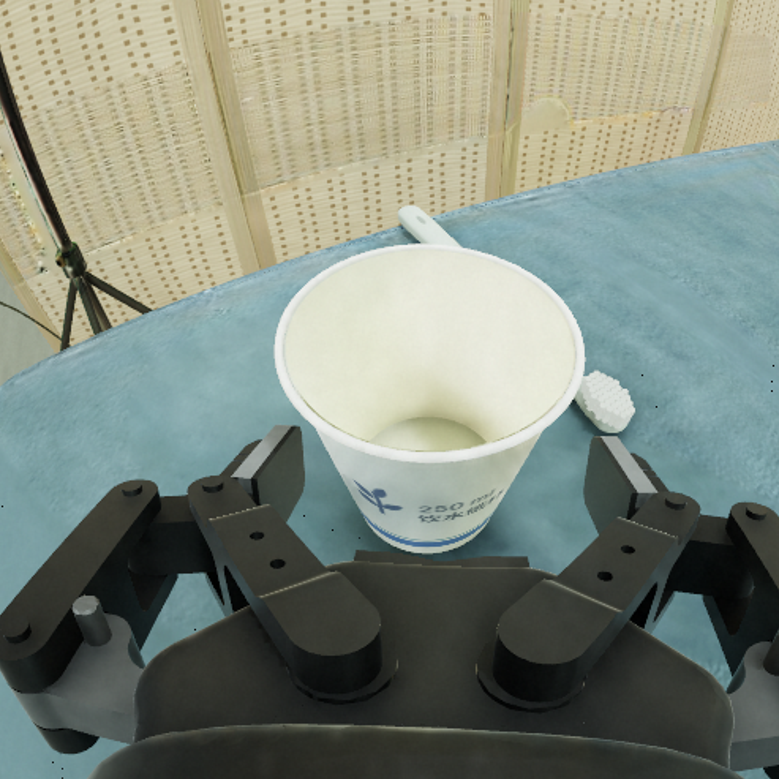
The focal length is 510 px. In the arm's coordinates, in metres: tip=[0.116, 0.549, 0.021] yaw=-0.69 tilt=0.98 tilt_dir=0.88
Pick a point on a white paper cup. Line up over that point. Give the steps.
White paper cup: pixel (454, 349)
Spot straight below the gripper: (442, 498)
Error right in the picture ≈ 0.001 m
Error up in the picture ≈ 0.038 m
Picture right, in the arm's axes = (cos(yaw), sin(yaw)) = (cos(-0.69), sin(-0.69)) = (0.771, -0.637)
Picture up, in the arm's axes = (-sin(yaw), cos(yaw)) = (0.637, 0.771)
Move = error right × picture right + error up × picture up = 0.001 × (0.771, -0.637) + 0.038 × (0.637, 0.771) = (0.025, 0.029) m
Goal = tip + move = (0.116, 0.549) + (0.025, 0.029) = (0.141, 0.578) m
Length of the move = √(0.025² + 0.029²) = 0.038 m
Lined up to begin with (within 0.02 m)? 0.038 ≥ 0.02, so no
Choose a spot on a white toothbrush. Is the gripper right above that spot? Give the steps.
White toothbrush: pixel (609, 416)
Spot straight below the gripper: (442, 498)
Error right in the picture ≈ 0.066 m
Error up in the picture ≈ 0.038 m
Picture right, in the arm's axes = (cos(yaw), sin(yaw)) = (cos(-0.69), sin(-0.69)) = (0.771, -0.637)
Picture up, in the arm's axes = (-sin(yaw), cos(yaw)) = (0.637, 0.771)
Move = error right × picture right + error up × picture up = 0.066 × (0.771, -0.637) + 0.038 × (0.637, 0.771) = (0.075, -0.013) m
Goal = tip + move = (0.116, 0.549) + (0.075, -0.013) = (0.191, 0.536) m
Length of the move = √(0.075² + (-0.013)²) = 0.076 m
Lined up (within 0.02 m)? 0.076 ≥ 0.02, so no
